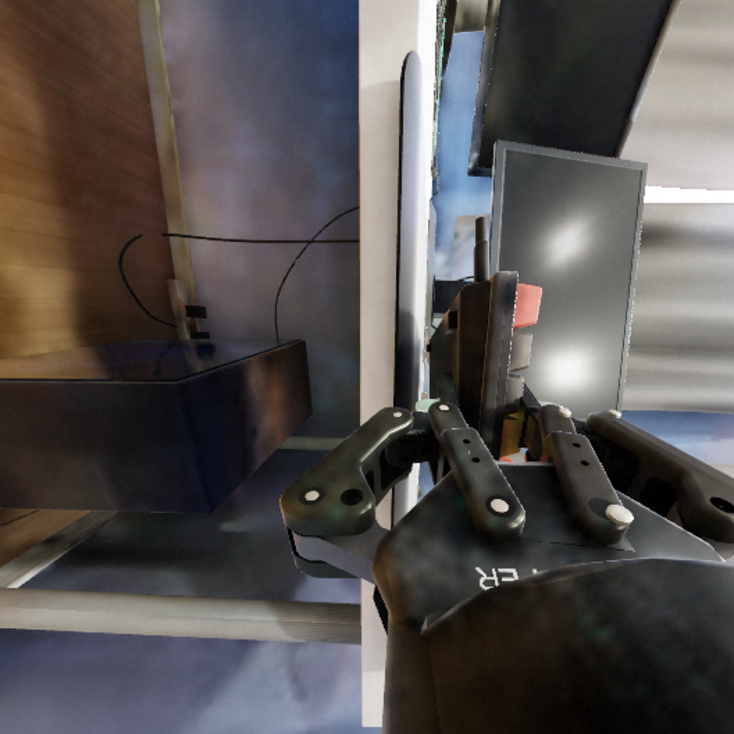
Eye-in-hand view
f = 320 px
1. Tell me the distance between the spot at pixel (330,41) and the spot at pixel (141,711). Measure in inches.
About 54.3 in.
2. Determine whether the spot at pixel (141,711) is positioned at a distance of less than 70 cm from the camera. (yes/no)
Yes.
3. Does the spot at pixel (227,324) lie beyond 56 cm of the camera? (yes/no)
Yes.
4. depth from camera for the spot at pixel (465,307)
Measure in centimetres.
About 14.1 cm.
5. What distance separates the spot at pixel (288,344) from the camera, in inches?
About 31.3 in.
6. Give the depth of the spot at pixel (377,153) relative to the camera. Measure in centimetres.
About 22.8 cm.
